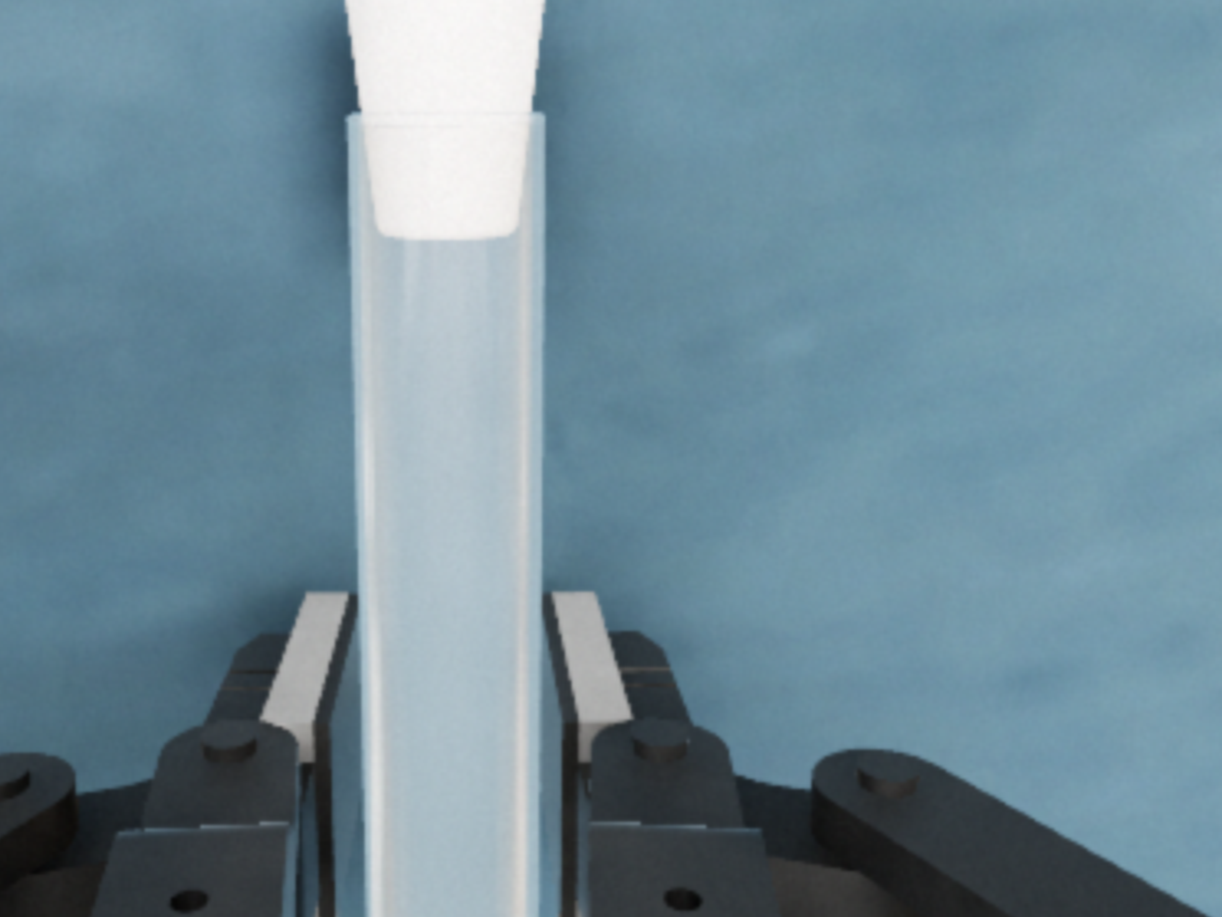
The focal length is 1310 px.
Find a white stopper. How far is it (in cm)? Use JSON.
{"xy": [399, 34], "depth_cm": 12.9}
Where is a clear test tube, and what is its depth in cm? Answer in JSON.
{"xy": [471, 251], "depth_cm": 13.2}
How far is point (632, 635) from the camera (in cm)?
15.2
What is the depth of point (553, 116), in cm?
15.1
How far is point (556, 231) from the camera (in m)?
0.154
